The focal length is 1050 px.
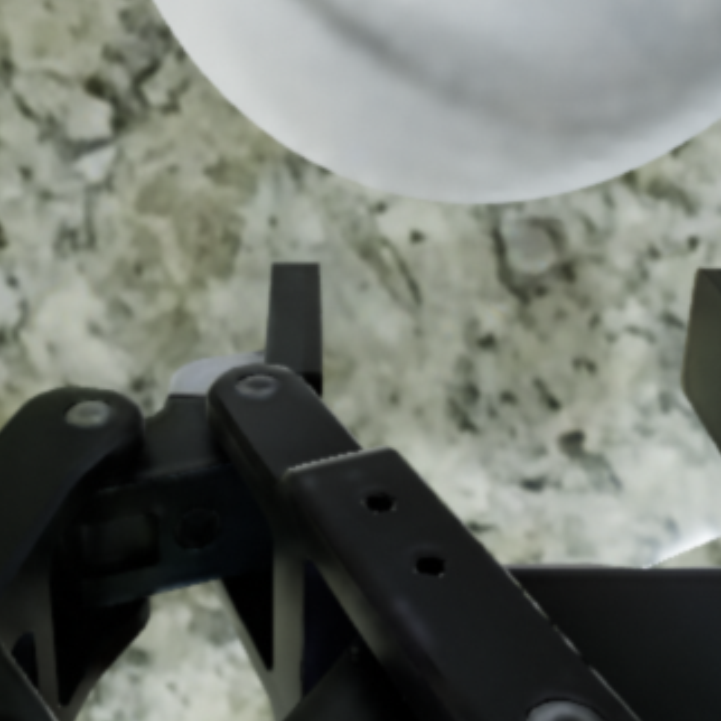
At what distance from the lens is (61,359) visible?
196 mm

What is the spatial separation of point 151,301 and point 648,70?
11.3cm

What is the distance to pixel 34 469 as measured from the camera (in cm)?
10.4

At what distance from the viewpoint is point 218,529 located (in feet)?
0.394

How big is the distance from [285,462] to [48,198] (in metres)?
0.110

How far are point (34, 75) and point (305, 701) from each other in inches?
5.77

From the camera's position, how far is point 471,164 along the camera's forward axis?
142 millimetres

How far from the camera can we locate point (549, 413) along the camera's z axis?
204 millimetres

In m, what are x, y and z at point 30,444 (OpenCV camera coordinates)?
(-0.034, 0.008, 0.108)

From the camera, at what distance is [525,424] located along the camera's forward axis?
20.3cm

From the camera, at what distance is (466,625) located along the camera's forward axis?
0.268 feet

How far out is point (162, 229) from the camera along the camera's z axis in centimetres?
19.6

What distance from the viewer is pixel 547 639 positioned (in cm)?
8.1

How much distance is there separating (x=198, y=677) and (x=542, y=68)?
0.136 m

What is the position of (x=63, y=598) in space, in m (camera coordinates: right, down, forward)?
(-0.033, 0.026, 0.119)

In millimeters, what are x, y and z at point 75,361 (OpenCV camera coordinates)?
(-54, 0, 196)
